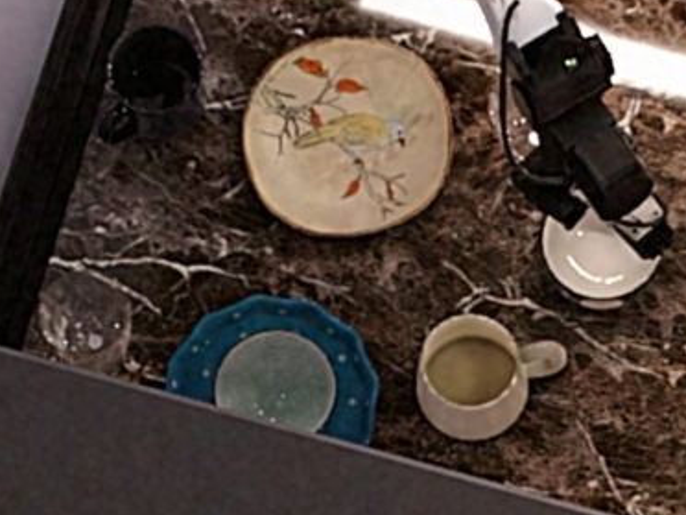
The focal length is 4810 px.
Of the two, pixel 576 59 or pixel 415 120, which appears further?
pixel 415 120

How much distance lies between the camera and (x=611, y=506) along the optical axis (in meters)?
4.384

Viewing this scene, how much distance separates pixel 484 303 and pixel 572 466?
6.92 inches

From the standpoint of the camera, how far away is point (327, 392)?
14.382ft

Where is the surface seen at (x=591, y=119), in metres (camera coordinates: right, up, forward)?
(0.213, 0.119, 4.146)

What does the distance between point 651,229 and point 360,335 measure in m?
0.338

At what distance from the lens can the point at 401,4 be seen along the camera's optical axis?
4.546 m

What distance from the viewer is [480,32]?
453.3 centimetres

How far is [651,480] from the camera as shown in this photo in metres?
4.389

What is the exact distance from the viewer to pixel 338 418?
4.411m

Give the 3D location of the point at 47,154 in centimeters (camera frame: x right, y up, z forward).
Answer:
(-28.0, 9.8, 456.1)

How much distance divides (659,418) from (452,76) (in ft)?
1.261

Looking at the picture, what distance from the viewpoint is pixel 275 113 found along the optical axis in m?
4.505

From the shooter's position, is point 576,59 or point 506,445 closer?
point 576,59

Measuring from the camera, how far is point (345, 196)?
14.695 feet

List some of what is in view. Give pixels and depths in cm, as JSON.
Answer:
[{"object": "tan plate", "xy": [329, 98], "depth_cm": 451.0}, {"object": "cream mug", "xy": [471, 392], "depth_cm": 441.6}, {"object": "clear drinking glass", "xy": [98, 322], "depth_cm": 445.9}]

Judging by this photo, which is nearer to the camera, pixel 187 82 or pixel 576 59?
pixel 576 59

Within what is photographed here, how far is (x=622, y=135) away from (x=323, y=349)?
364 mm
